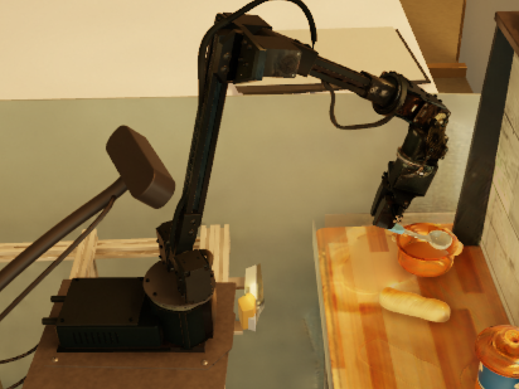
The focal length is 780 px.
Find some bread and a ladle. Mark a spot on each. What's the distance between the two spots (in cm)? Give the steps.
Bread: at (422, 304), depth ≈ 104.1 cm
Ladle: at (441, 243), depth ≈ 109.3 cm
Difference in the image plane ≈ 8.6 cm
Depth difference = 109.3 − 104.1 = 5.2 cm
Distance = √(difference in the image plane² + depth difference²) = √(8.6² + 5.2²) = 10.0 cm
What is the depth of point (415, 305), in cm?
104.2
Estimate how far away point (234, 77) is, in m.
0.770
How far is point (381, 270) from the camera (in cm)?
113.3
